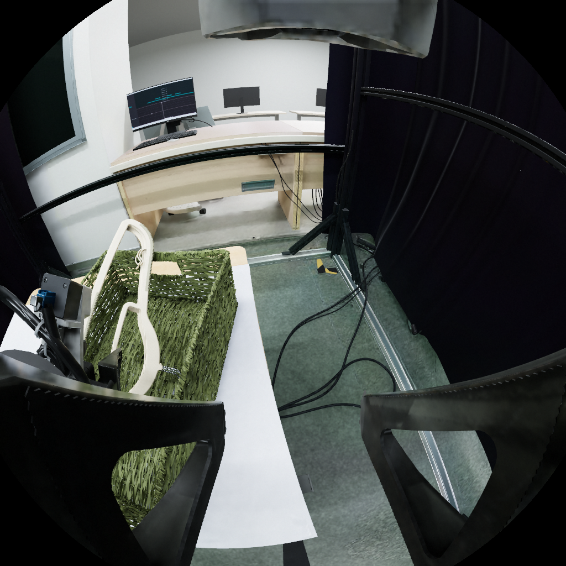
[request] Is the beige clothes hanger near (146, 385) less than 500 millimetres away from where the picture was taken? Return a boolean.
[reply] true
[request] Is pixel (408, 297) less than 2000 millimetres away from where the picture was taken? Return a boolean.
[reply] true
[request] Is pixel (56, 184) less than 530 millimetres away from where the picture was taken? Return a boolean.
[reply] false
[request] Is pixel (200, 130) less than 900 millimetres away from where the picture was taken? Return a boolean.
[reply] false
[request] Is pixel (402, 283) less than 2100 millimetres away from where the picture was taken? Return a boolean.
[reply] true
[request] Is pixel (403, 213) less than 800 millimetres away from where the picture was taken? Return a boolean.
[reply] false
